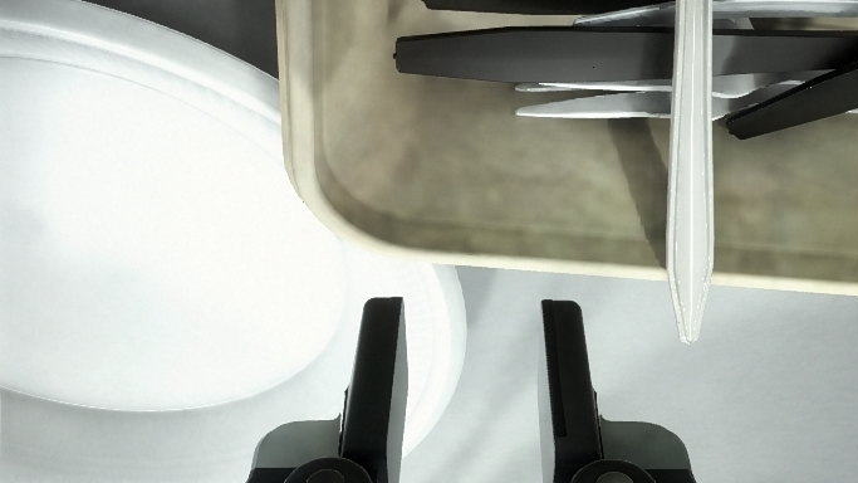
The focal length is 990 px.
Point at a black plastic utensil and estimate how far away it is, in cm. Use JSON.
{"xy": [609, 62], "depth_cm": 20.9}
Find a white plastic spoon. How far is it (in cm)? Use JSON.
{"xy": [684, 199], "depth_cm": 21.0}
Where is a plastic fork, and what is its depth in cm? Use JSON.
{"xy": [629, 106], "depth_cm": 21.8}
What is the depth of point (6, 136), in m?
0.25
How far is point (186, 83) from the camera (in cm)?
21.3
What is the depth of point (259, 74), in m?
0.21
